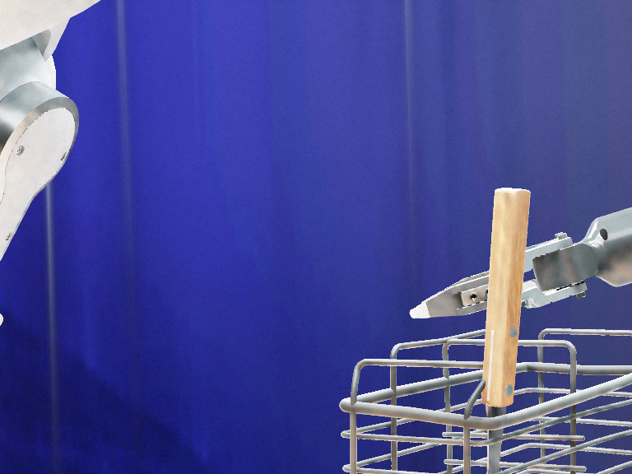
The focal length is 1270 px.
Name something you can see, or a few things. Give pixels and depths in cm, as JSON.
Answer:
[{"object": "wire cutlery basket", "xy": [360, 405], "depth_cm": 60.3}, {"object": "wooden handled utensil", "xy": [503, 336], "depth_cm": 56.6}]

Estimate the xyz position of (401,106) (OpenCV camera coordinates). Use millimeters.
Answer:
(121, -184, 1793)

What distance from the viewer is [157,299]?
6.286 ft

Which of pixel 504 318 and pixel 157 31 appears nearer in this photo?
pixel 504 318

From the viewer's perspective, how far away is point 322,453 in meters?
1.826

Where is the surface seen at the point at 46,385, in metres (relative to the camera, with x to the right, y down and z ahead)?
(-0.428, 0.236, 2.023)

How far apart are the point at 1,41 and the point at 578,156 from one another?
125.0cm

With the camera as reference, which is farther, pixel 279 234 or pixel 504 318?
pixel 279 234

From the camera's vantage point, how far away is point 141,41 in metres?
1.923

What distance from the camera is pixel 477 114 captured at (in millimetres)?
1745

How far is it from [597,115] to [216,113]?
0.573 m

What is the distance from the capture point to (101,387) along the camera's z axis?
197.1cm

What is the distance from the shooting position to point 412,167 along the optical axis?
69.72 inches

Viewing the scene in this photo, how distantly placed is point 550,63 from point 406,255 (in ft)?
1.084

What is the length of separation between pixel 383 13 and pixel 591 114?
33.7 cm

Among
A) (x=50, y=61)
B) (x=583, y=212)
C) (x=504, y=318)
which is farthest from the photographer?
(x=583, y=212)

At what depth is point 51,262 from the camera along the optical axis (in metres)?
2.009

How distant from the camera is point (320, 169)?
1826mm
